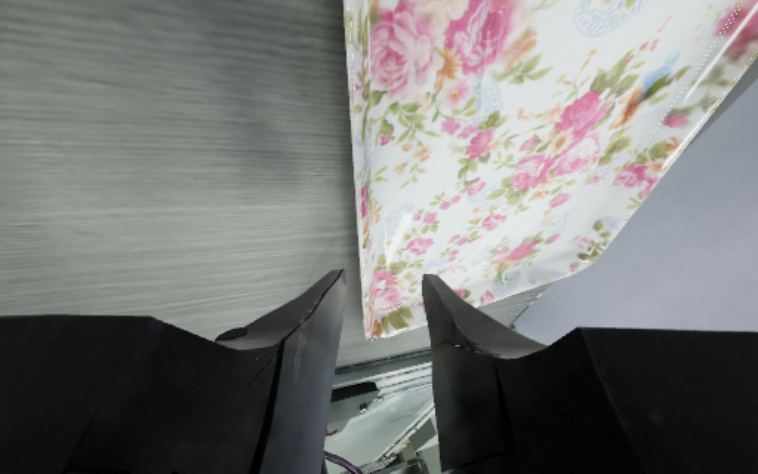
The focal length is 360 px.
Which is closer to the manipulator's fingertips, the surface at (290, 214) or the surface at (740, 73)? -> the surface at (290, 214)
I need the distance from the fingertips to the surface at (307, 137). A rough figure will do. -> 6 cm
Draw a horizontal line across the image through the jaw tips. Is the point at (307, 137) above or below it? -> above
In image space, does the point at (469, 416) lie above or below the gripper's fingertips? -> below
